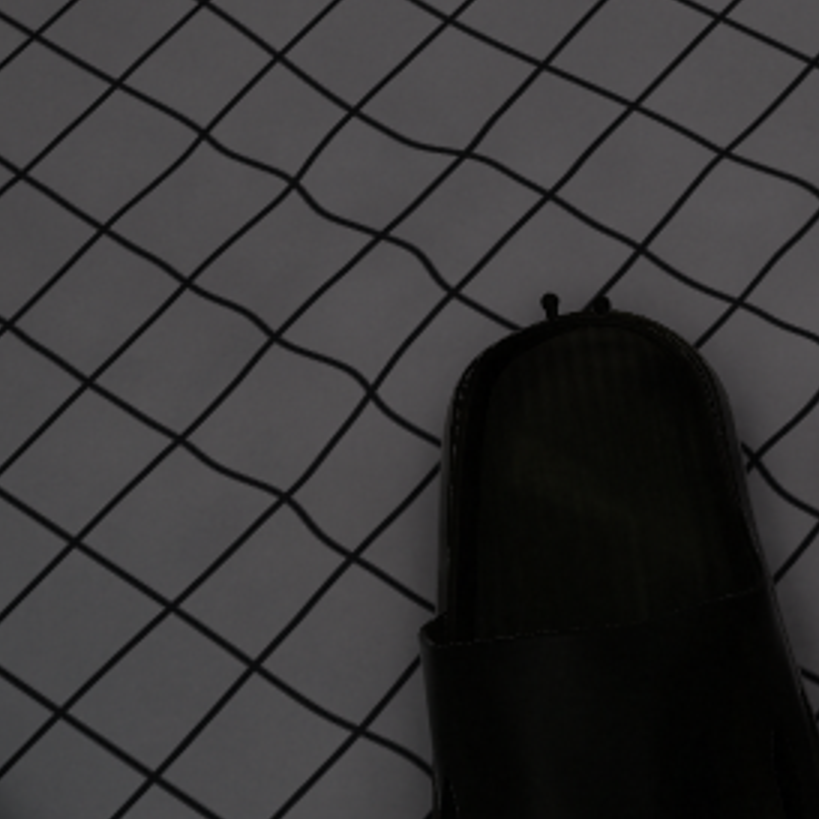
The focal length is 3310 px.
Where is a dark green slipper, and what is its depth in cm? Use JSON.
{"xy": [616, 661], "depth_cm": 90.6}
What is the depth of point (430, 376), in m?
1.044
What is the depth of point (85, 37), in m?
1.132
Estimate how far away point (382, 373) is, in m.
1.046
